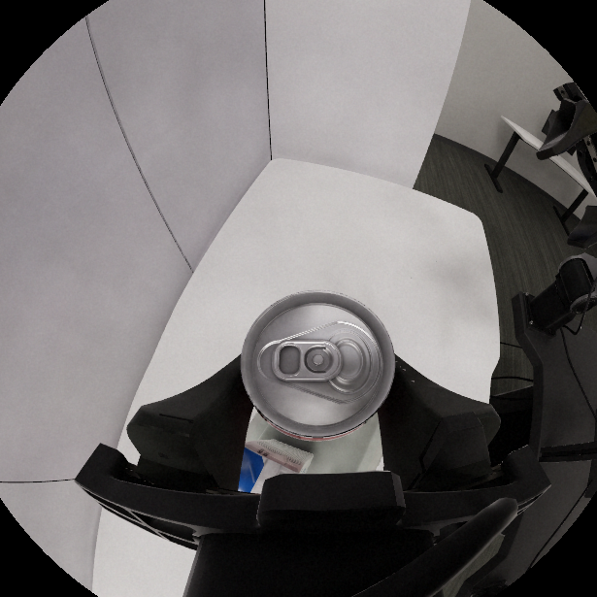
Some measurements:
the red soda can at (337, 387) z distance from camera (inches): 3.1
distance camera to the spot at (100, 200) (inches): 7.2
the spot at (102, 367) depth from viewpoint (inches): 9.2
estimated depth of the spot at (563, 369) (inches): 11.7
